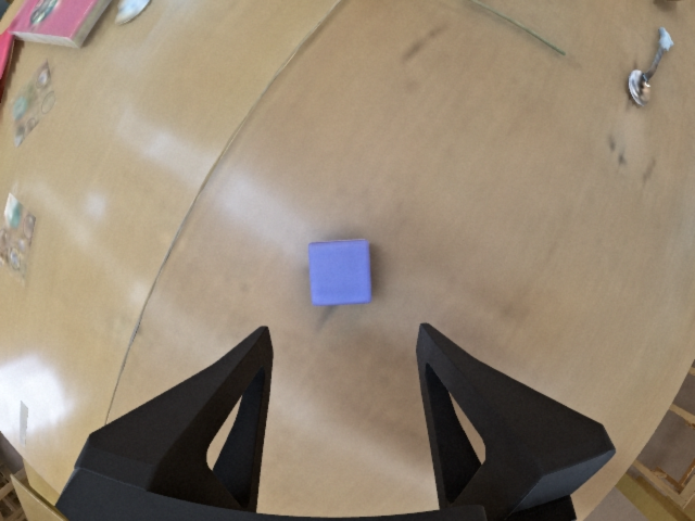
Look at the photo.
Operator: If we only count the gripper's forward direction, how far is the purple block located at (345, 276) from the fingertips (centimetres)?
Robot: 4.0
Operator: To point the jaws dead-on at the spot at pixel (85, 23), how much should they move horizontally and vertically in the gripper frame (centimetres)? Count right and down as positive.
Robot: -20.6, -17.5
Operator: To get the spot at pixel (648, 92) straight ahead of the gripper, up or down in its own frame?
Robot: up
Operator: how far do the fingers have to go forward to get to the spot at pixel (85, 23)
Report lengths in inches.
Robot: 5.4
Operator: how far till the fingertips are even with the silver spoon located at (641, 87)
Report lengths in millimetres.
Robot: 122
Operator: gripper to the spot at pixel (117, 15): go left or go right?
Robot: left
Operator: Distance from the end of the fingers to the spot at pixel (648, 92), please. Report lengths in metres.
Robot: 0.307
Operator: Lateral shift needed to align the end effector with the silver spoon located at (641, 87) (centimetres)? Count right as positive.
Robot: 24.9
